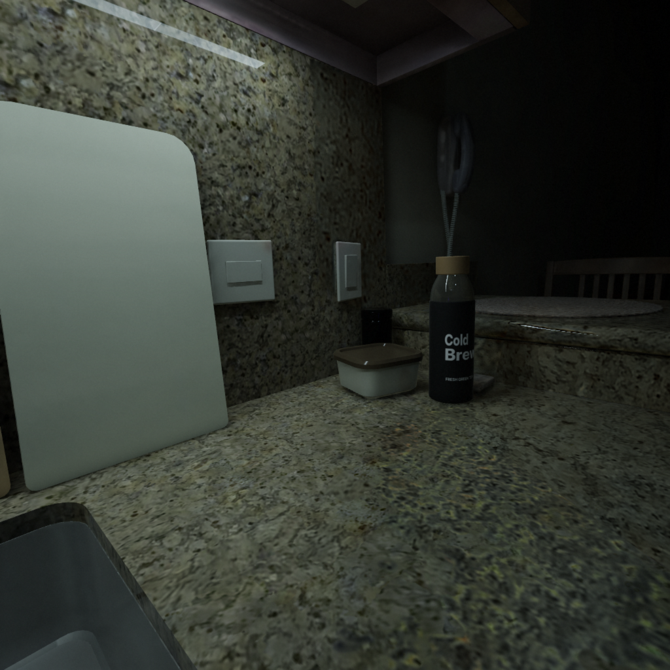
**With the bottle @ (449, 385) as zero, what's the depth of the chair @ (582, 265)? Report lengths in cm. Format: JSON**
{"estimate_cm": 87.4}

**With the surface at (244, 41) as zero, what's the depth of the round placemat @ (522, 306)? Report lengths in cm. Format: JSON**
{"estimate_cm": 25.4}

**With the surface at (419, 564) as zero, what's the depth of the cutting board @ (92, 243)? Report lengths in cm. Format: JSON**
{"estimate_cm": 17.1}

